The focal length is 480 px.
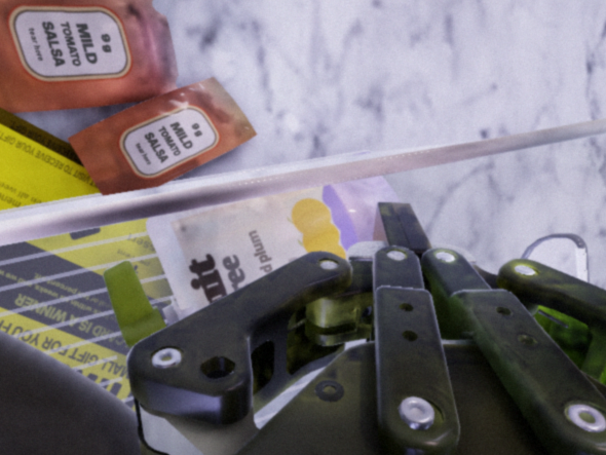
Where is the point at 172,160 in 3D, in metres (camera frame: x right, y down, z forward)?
(-0.053, -0.027, 0.194)

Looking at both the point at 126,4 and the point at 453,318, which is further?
the point at 126,4

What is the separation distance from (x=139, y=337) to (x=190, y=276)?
0.03 m

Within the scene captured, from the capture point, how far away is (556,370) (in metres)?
0.08

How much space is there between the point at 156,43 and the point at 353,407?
16.7 cm

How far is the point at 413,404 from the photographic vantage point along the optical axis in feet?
0.24

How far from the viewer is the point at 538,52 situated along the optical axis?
0.27m

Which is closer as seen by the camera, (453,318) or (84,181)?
(453,318)

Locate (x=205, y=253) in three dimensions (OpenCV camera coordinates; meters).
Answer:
(-0.039, 0.010, 0.192)

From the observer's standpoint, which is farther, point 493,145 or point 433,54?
point 433,54

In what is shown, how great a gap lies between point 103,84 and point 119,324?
0.09 meters

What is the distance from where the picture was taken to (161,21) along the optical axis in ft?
0.64

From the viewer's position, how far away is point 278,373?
0.11 m

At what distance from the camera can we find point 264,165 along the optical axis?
21.7cm

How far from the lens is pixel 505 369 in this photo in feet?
0.28

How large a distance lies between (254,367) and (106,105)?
13.0 centimetres

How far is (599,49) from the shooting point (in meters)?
0.28
